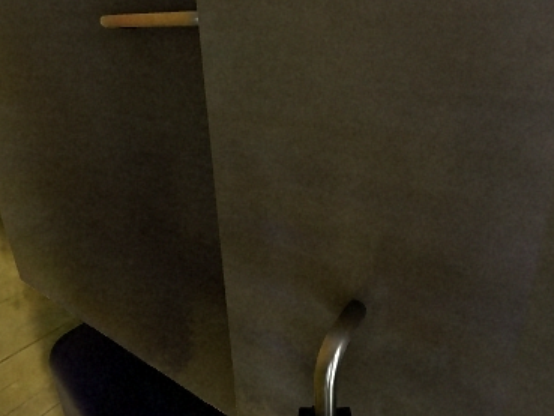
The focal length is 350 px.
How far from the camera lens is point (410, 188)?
0.108m

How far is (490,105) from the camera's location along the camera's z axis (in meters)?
0.083

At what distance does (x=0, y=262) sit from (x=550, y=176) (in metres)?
0.870

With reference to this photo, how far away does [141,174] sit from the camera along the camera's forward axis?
1.142ft

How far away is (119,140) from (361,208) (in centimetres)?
29.1

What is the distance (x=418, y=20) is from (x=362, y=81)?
0.024 m

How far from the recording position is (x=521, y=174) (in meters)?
0.085

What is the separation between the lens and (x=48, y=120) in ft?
1.380

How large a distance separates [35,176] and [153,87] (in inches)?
11.22

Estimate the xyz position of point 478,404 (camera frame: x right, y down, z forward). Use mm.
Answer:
(74, 67, 124)

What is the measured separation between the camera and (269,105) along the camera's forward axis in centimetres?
13.0

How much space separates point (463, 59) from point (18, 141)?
541 millimetres

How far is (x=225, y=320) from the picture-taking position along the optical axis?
35.2 cm

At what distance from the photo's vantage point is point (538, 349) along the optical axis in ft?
0.336

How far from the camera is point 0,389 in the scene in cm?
82.7

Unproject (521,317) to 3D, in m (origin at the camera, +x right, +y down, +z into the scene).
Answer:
(0.077, 0.032, 0.102)

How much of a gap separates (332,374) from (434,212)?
0.064 metres

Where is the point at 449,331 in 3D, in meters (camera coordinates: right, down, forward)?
(0.062, 0.040, 0.120)
